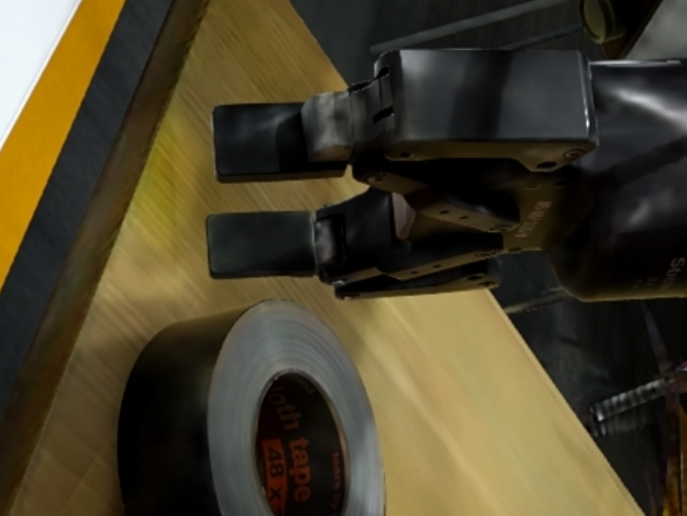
Calculate the distance from the grey tape roll at 208,443 to point 436,392. Tell me briefly.

Straight line: 0.312 m.

How far off is point 646,234 from whoever took this picture? Answer in a sentence.

It's 0.454 m away.

how far away is the grey tape roll at 208,443 from the camera in this shot
Answer in a sentence.

It's roughly 0.617 m from the lens.

Order point 369,198 and point 100,507 by distance to the camera: which is closest? Answer in a sentence.

It's point 369,198.

Going by depth from the camera, is point 436,392 the nearer one relative to point 3,308?

Yep.

Would you say point 584,465 sits under 0.8 m away from the camera?

Nope.

